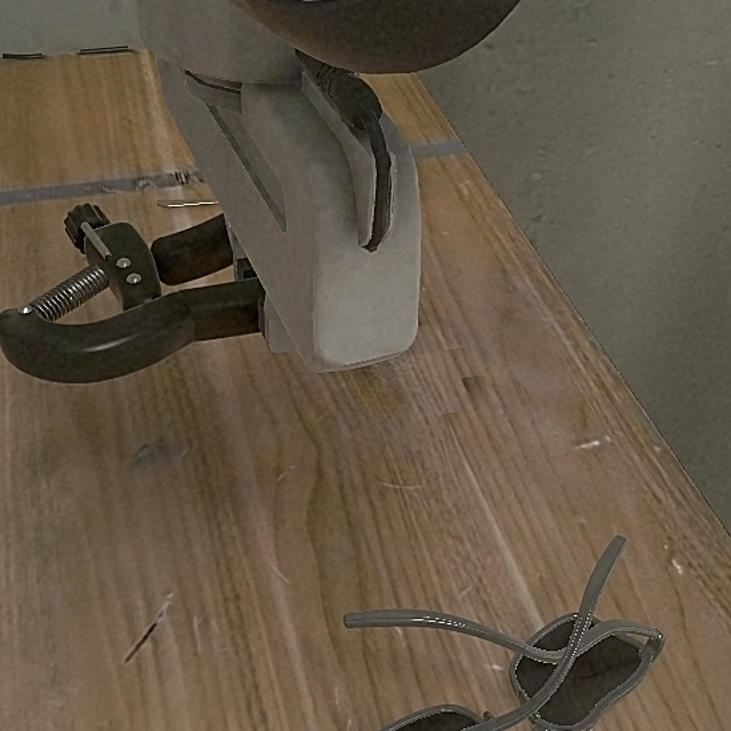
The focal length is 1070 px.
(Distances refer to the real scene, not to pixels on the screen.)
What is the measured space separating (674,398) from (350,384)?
903 millimetres

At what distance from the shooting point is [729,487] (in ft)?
5.088

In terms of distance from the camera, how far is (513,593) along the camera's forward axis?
0.484 meters

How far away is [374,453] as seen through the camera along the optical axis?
550 millimetres

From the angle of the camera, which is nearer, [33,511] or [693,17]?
[33,511]

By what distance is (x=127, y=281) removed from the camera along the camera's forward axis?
1.398ft

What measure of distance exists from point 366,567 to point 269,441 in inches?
3.77

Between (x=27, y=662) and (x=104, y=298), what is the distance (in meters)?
0.253

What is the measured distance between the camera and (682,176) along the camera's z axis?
1.159 meters

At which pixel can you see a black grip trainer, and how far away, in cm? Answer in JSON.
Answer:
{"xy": [29, 330], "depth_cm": 39.9}

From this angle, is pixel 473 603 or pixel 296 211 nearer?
pixel 296 211

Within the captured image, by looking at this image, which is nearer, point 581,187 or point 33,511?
point 33,511

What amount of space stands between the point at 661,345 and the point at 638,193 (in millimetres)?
240

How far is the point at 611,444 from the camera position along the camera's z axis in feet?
1.835

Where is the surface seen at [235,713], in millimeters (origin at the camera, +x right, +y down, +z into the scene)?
(-52, 140, 435)

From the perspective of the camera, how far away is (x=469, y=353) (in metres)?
0.613

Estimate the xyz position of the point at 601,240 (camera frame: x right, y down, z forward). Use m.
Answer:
(0.264, -0.140, 1.189)

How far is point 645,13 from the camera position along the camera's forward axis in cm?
102.0
